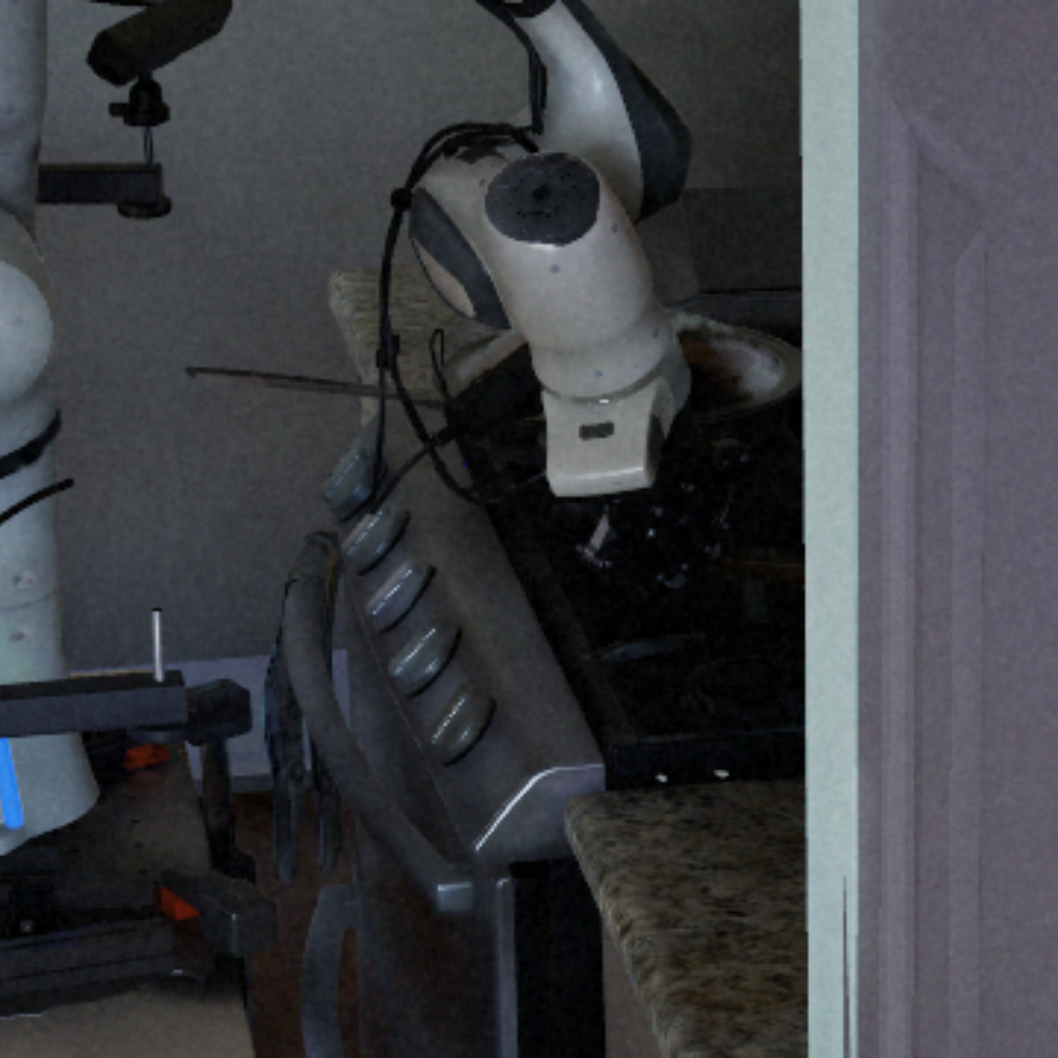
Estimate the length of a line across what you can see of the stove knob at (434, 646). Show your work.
Real size ≈ 5.6 cm
Endpoints: (398, 687), (455, 623)
Size in pixels = sqrt((455 - 398)^2 + (687 - 623)^2) = 86 px
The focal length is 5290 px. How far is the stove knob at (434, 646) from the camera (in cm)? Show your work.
Distance = focal length * real size / size in pixels = 5290 * 5.6 / 86 = 344.5 cm
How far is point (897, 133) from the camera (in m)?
2.16
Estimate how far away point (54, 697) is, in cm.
273.0
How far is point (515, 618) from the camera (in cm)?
350.0
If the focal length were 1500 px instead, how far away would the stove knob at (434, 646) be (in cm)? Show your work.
Distance = focal length * real size / size in pixels = 1500 * 5.6 / 86 = 97.7 cm
